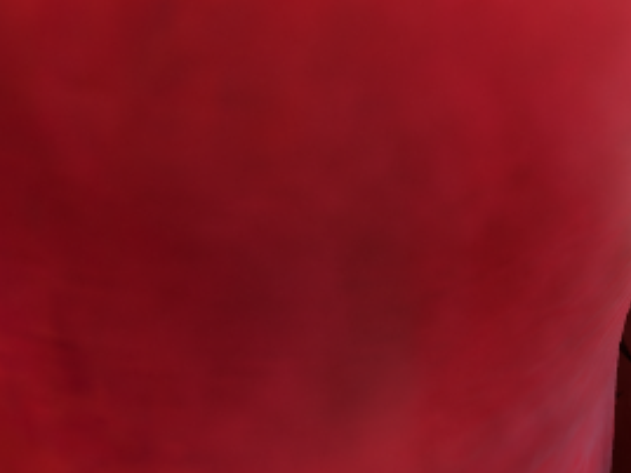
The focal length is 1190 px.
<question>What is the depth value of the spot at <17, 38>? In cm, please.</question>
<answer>About 3.2 centimetres</answer>
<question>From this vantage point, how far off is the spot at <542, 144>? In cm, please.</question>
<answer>About 3.6 centimetres</answer>
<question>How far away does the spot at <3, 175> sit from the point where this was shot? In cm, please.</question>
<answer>About 3.6 centimetres</answer>
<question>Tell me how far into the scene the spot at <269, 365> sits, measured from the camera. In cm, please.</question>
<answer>About 4.3 centimetres</answer>
